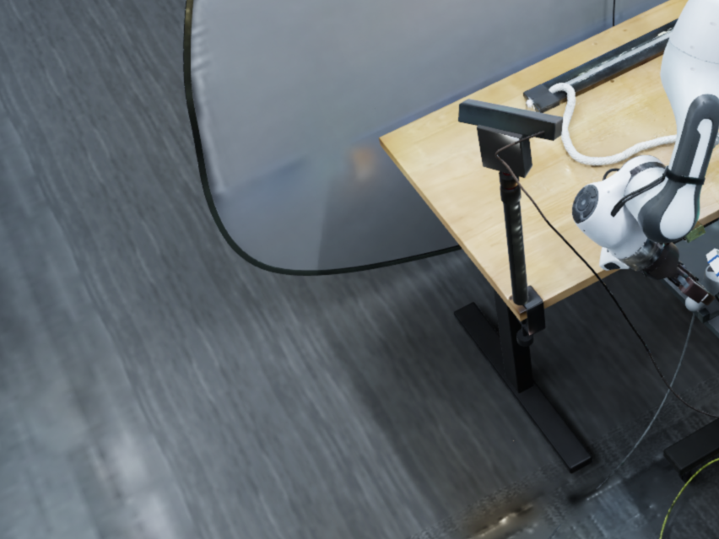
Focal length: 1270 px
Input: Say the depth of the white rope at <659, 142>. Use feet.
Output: Roughly 9 feet from the viewpoint.
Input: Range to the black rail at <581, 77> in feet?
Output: Its depth is about 9 feet.
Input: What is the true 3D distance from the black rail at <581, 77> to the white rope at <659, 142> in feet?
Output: It's about 1 foot.
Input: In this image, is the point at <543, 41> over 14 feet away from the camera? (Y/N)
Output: N
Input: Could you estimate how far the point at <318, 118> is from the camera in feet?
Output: 10 feet from the camera.
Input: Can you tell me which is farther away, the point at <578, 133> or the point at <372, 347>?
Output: I'd go with the point at <372, 347>.
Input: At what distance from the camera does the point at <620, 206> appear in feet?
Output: Its depth is about 7 feet.
